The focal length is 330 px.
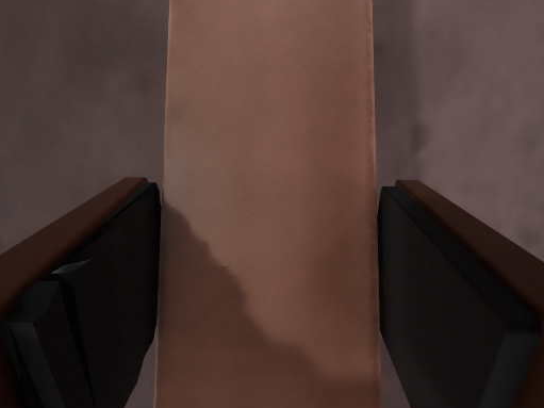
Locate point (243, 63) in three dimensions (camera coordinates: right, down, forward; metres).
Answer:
(-0.005, -0.027, 0.061)

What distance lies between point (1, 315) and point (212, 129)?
0.041 meters

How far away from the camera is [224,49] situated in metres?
0.062

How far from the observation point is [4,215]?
16.2 centimetres

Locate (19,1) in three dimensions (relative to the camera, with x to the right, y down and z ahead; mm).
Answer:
(-117, -94, 149)

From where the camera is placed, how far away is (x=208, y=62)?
0.061 meters

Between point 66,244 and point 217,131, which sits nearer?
point 66,244

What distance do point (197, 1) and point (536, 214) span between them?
18.2 cm

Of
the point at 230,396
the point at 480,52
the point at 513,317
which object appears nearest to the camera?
the point at 513,317

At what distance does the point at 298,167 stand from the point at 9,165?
167 millimetres

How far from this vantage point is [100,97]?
15.5 cm

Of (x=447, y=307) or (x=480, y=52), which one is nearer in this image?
(x=447, y=307)

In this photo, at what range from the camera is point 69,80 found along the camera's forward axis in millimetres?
154

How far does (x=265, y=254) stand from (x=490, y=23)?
0.166 meters

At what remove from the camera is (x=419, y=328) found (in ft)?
0.145

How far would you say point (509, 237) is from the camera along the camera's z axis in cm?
16.4

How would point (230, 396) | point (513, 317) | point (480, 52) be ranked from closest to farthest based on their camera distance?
1. point (513, 317)
2. point (230, 396)
3. point (480, 52)

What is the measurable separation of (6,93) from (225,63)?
0.152 meters

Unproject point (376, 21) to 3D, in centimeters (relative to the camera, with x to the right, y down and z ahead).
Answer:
(4.8, -8.5, 15.0)

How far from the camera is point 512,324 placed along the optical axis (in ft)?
0.092

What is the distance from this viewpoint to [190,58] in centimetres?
6.1

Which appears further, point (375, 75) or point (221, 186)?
point (375, 75)
